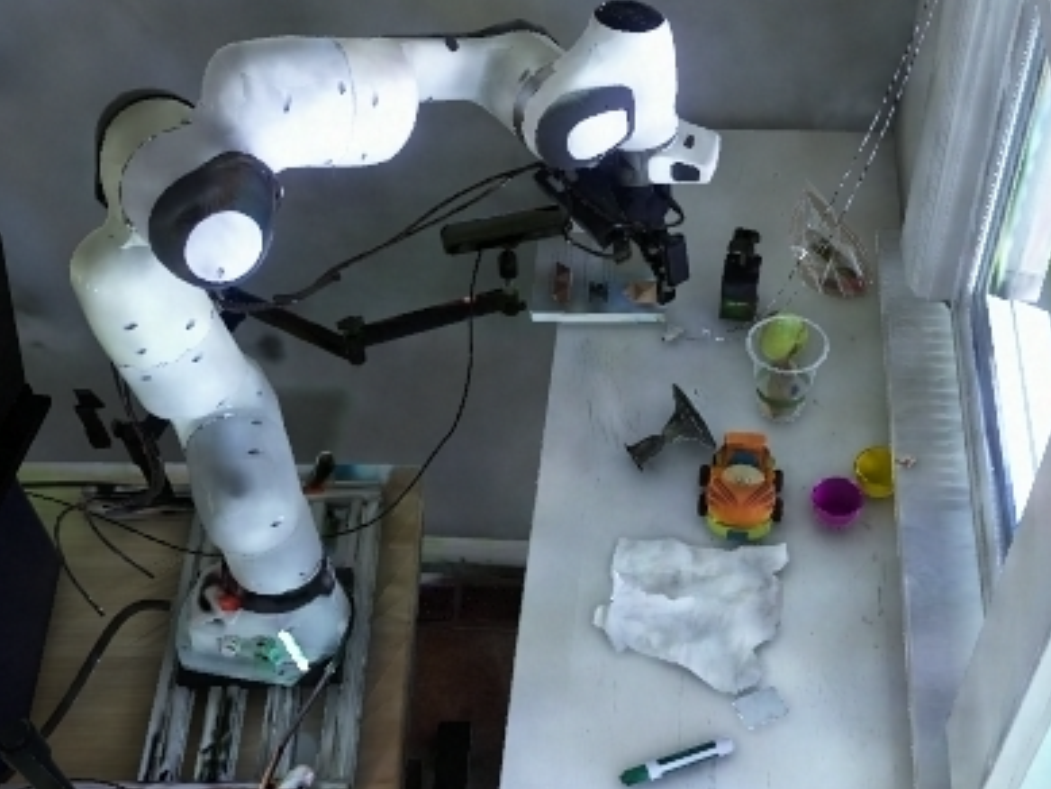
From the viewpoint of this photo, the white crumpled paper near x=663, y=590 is 1.5 meters away.
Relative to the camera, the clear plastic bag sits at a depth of 1.8 meters.
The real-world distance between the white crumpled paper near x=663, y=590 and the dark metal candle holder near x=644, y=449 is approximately 0.2 meters.
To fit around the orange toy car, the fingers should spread 0.1 meters.
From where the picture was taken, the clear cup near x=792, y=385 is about 1.6 meters away.
